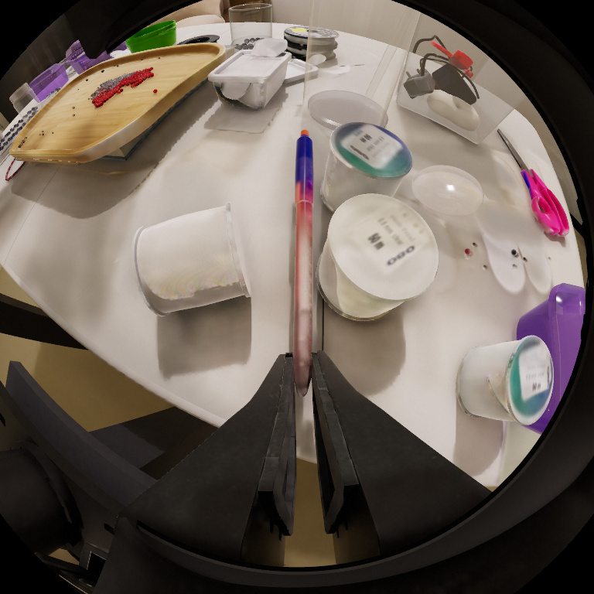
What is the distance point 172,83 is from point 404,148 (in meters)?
0.222

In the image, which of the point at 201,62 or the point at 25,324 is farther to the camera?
the point at 25,324

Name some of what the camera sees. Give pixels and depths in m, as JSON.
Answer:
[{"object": "pink scissors", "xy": [554, 208], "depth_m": 0.172}, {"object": "white plastic case", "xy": [266, 76], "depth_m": 0.149}, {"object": "white cylinder", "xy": [521, 371], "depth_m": 0.088}, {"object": "pen", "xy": [305, 168], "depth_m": 0.122}, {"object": "wooden tray", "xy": [128, 114], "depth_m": 0.148}]

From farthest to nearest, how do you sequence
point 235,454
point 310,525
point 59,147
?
1. point 310,525
2. point 59,147
3. point 235,454

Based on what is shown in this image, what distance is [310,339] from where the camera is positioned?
99mm

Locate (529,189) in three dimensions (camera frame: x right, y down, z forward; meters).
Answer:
(0.272, -0.126, 0.187)

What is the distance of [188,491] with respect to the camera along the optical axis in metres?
0.029

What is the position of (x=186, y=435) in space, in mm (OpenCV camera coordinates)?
(-127, 159, 241)

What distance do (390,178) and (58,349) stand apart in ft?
4.560

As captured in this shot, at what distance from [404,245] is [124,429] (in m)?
0.270

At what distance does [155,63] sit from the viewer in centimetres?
18.2

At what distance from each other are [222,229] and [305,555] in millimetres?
1192

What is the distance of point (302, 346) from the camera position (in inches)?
3.82

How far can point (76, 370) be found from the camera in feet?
2.566

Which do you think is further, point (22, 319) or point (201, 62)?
point (22, 319)

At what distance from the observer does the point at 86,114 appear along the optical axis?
154 millimetres

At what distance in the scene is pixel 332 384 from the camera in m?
0.066

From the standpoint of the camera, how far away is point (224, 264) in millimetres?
100
